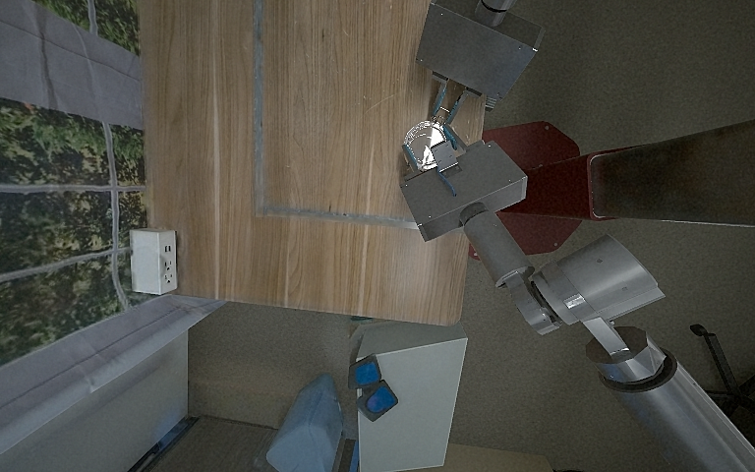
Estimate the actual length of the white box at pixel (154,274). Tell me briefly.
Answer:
Approximately 0.146 meters.
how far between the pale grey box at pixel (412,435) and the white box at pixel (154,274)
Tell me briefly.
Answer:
Approximately 1.286 meters.
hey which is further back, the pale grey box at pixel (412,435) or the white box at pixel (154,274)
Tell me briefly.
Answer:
Farther: the pale grey box
